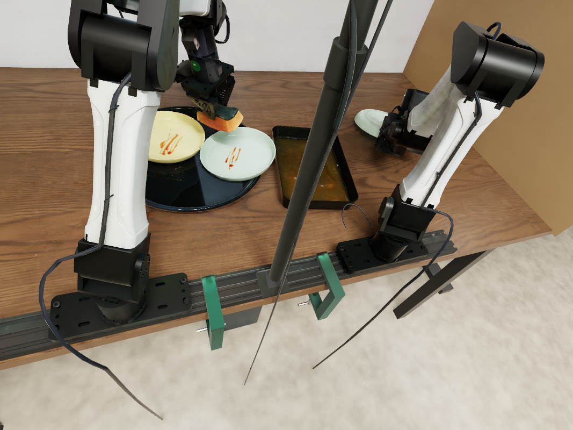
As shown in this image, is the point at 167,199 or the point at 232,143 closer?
the point at 167,199

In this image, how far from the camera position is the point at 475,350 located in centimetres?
142.0

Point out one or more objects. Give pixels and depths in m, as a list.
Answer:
- pale green plate (252, 160): 0.788 m

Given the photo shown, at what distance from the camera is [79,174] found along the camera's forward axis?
2.276 ft

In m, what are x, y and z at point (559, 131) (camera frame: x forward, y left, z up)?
(0.818, -0.707, 0.216)

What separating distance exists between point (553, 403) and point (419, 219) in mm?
1415

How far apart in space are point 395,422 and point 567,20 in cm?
133.9

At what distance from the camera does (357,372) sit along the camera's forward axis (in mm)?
1267

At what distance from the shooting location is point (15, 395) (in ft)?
3.37

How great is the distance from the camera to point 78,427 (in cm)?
100.8

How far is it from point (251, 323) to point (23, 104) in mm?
1015

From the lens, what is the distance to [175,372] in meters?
1.15

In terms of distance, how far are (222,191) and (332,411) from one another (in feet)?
3.09

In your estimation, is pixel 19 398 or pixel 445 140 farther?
pixel 19 398

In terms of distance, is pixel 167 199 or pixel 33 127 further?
pixel 33 127

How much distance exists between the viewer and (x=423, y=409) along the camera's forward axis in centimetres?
123.0

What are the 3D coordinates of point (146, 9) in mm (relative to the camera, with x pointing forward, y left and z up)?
(319, 139, 205)

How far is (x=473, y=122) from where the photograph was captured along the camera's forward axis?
455 millimetres
